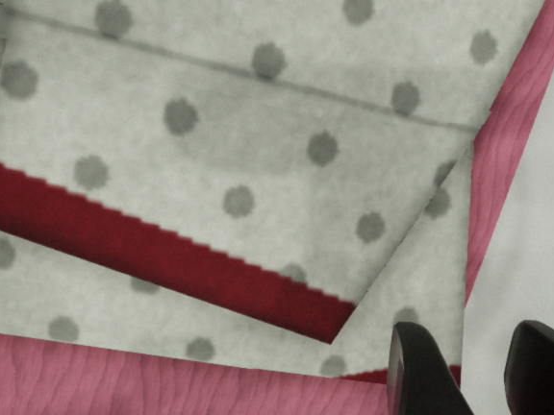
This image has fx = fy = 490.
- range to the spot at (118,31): 11 centimeters
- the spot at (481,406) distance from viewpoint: 25 centimeters
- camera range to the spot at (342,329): 14 centimeters
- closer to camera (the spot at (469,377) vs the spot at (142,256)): the spot at (142,256)
